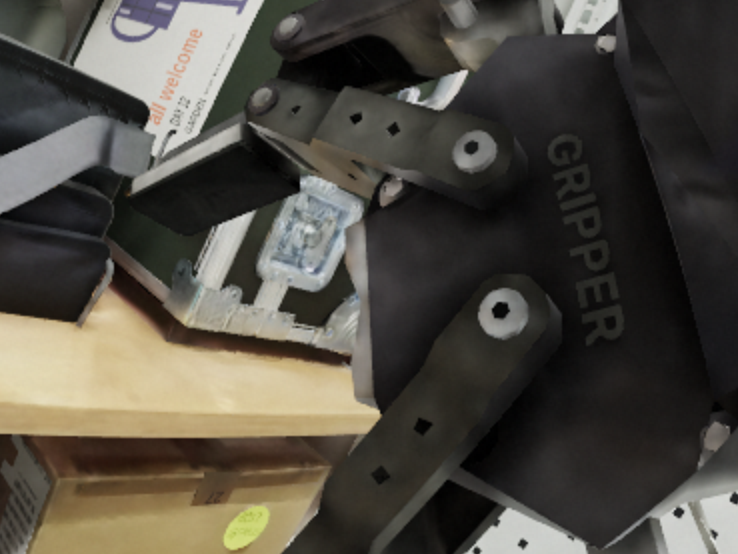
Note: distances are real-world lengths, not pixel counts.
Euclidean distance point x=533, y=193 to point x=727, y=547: 562 millimetres
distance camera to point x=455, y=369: 89 millimetres
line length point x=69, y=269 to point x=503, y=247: 461 millimetres
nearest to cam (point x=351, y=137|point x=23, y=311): point x=351, y=137
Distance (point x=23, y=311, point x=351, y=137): 449 millimetres
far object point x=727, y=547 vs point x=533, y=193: point x=727, y=547
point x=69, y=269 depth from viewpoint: 490 millimetres
